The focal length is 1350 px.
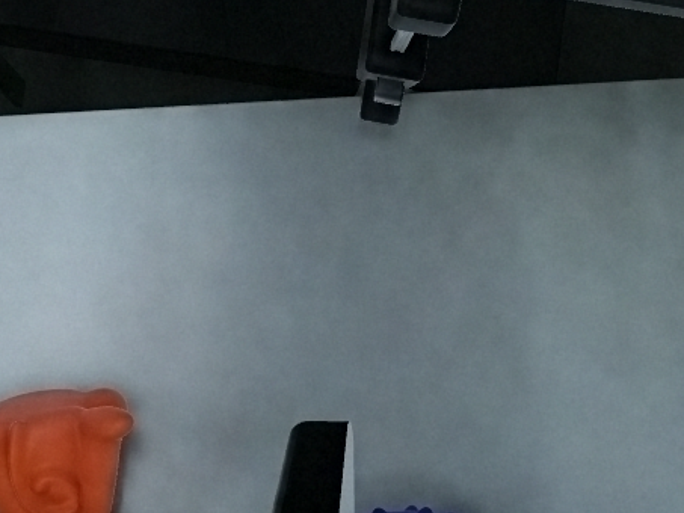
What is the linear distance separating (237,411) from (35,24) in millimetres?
622

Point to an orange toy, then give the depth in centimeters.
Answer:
(41, 512), 47.6 centimeters

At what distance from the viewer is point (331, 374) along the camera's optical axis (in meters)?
0.52

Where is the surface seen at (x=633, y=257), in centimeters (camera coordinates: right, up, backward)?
(11.5, 0.0, -53.2)

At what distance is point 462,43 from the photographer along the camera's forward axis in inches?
42.55

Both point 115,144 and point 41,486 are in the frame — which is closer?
point 41,486

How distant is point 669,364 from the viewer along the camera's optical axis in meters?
0.53

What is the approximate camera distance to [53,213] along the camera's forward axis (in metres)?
0.52

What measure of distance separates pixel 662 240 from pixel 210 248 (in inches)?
7.00

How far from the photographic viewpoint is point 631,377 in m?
0.53

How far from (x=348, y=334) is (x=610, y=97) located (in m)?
0.14

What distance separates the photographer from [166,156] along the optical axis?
0.52 metres

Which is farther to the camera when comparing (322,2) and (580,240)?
(322,2)

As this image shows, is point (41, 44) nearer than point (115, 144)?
No

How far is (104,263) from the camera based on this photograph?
1.701 feet

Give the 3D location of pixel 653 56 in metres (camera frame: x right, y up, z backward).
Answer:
(0.299, 0.192, -1.296)

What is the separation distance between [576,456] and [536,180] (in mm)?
110

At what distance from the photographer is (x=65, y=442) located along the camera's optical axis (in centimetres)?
47.5
